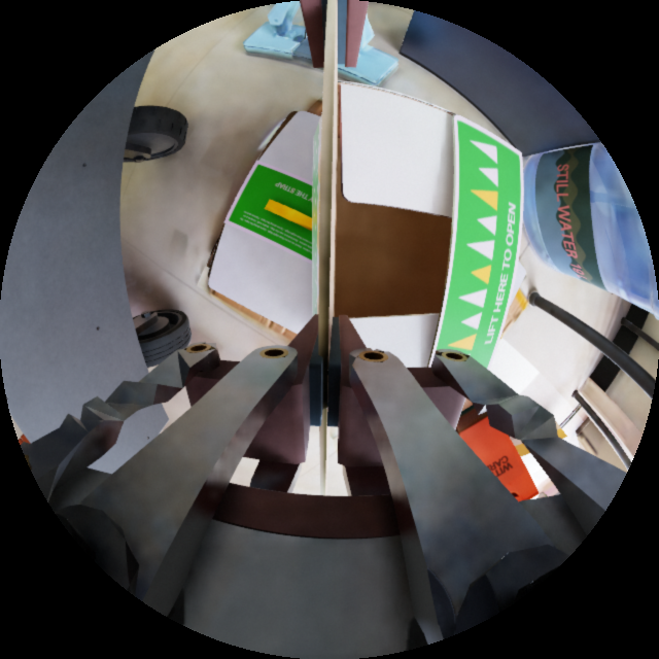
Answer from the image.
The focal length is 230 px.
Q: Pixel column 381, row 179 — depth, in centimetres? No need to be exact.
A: 14 cm
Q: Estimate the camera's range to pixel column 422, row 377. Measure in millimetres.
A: 45 mm
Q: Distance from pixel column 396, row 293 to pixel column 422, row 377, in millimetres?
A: 260 mm
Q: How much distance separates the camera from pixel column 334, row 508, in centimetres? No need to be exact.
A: 2 cm
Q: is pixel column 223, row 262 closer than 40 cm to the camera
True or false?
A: True
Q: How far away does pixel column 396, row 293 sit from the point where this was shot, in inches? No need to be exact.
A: 11 in
